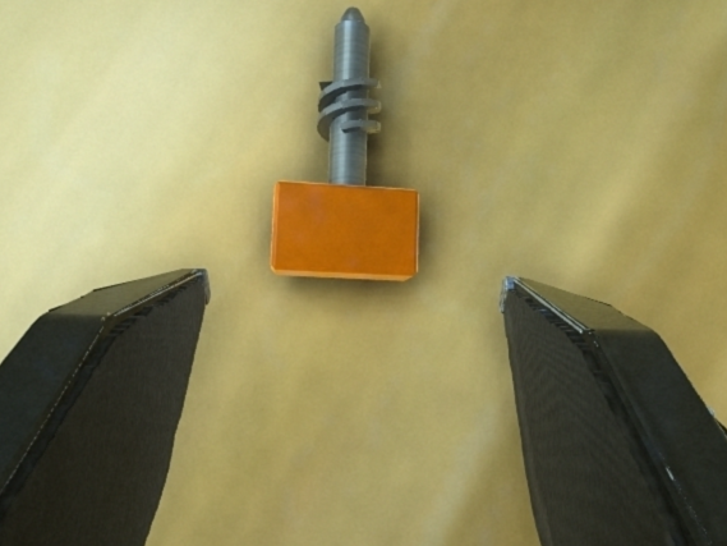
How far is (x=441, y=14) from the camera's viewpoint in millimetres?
120

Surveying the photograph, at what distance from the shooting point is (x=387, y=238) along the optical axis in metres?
0.103

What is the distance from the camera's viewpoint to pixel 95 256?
11.3cm

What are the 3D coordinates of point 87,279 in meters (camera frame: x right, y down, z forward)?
(-0.053, 0.001, 0.113)

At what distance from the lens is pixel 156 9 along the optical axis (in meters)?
0.120

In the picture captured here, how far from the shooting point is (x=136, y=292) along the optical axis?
0.230 feet

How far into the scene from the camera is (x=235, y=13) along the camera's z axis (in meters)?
0.120

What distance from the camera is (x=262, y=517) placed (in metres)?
0.107

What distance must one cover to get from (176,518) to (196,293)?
0.161ft

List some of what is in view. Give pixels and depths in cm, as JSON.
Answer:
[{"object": "screw", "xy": [317, 221], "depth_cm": 10.2}]

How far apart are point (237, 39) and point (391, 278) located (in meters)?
0.059

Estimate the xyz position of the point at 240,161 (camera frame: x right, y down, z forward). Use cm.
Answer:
(-2.4, -2.2, 11.6)

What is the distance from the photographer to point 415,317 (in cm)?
11.2

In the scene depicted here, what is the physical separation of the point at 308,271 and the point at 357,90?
0.035 meters

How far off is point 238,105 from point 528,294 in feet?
0.233
